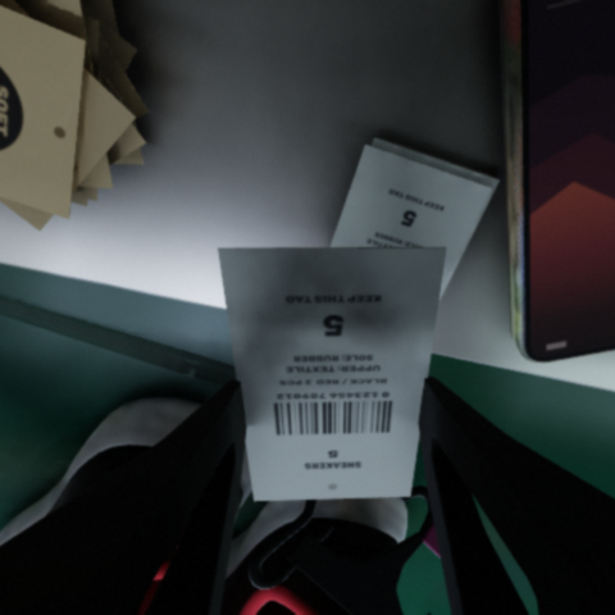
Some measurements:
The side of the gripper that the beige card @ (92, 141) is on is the left.
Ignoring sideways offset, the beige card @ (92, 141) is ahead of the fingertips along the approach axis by 4.4 centimeters.
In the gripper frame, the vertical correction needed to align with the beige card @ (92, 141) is 5.4 centimeters up.
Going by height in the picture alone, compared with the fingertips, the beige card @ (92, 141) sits higher.
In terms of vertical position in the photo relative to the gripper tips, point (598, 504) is further down.
